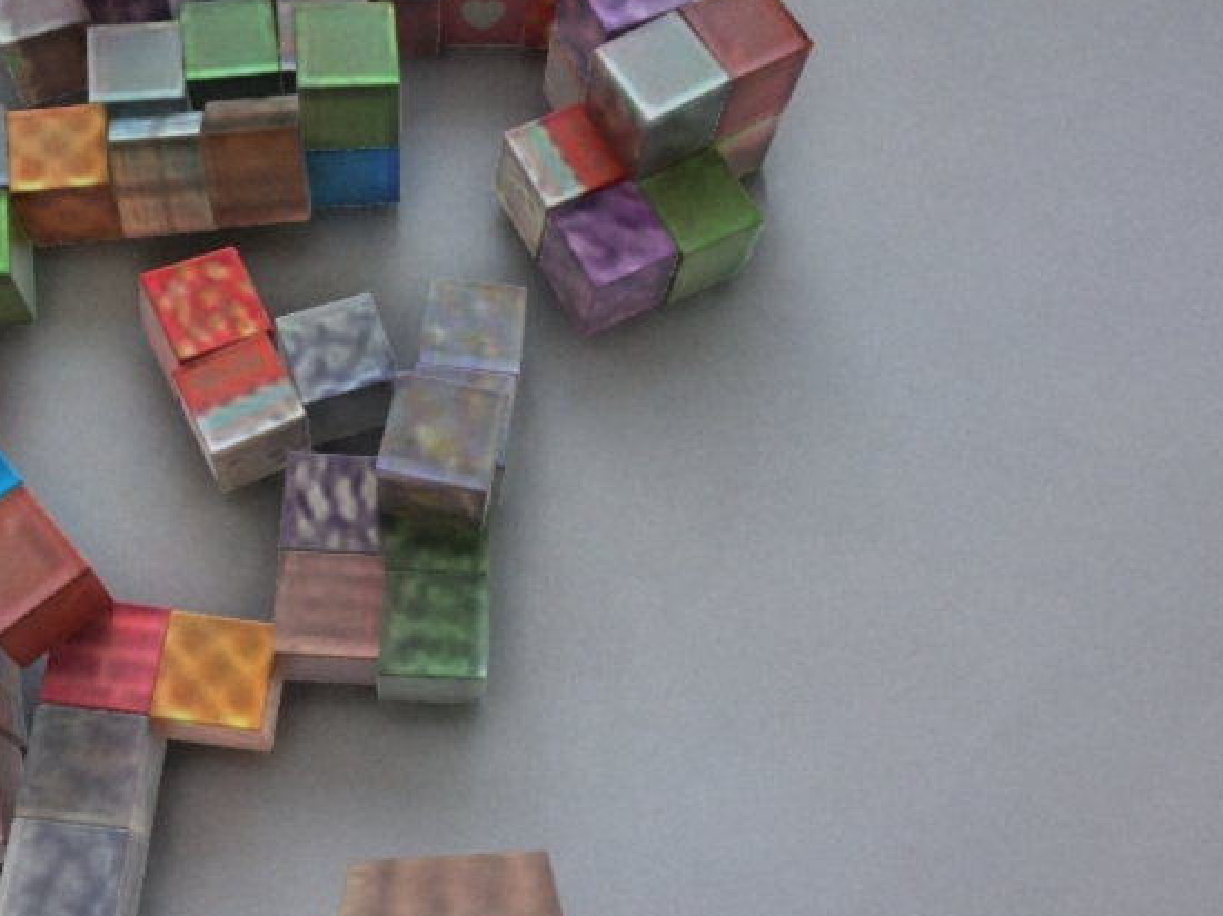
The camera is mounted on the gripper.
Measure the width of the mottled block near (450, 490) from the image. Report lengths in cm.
around 2.0 centimetres
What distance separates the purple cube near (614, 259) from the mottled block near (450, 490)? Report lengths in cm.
around 7.0 centimetres
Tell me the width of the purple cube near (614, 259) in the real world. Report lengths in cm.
around 2.8 centimetres
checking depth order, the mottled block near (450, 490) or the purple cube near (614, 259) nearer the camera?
the mottled block
